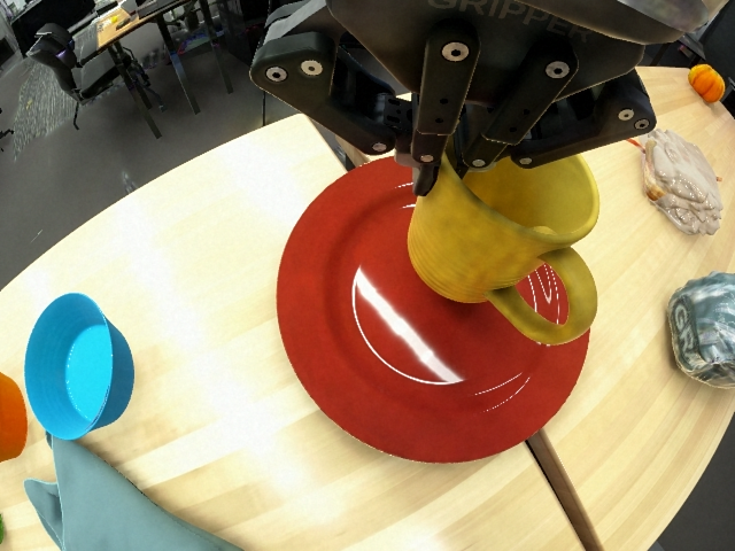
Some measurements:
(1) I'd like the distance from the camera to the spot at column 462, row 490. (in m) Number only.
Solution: 0.204
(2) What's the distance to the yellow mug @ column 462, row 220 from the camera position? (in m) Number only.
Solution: 0.136
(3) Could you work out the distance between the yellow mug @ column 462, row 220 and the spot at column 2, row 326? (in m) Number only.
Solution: 0.497
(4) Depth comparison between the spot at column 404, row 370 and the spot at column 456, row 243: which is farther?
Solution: spot at column 404, row 370
